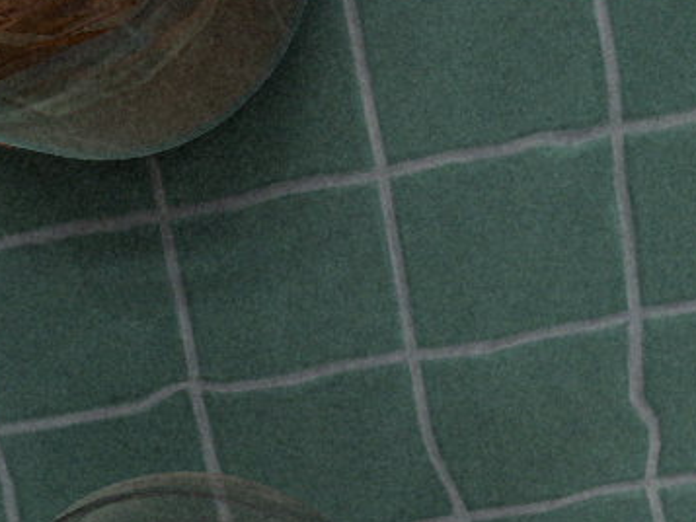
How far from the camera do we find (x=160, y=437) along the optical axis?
160 millimetres

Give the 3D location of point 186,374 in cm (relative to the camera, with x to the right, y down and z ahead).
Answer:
(-3.4, 2.5, 15.9)

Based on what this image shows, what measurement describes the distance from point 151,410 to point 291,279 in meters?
0.042

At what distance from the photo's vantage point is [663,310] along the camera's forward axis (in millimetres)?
153

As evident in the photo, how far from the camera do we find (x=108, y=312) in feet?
0.524

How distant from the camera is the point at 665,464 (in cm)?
15.4

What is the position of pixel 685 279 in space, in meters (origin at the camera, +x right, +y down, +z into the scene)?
(0.070, 0.004, 0.152)

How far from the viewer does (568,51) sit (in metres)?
0.152

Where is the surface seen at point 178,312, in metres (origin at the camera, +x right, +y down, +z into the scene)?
(-0.035, 0.012, 0.159)

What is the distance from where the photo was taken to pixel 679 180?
15.1 cm

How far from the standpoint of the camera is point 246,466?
6.27 inches

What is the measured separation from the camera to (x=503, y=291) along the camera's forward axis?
155mm

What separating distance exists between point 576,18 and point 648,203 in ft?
0.127

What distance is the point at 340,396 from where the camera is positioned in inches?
6.21
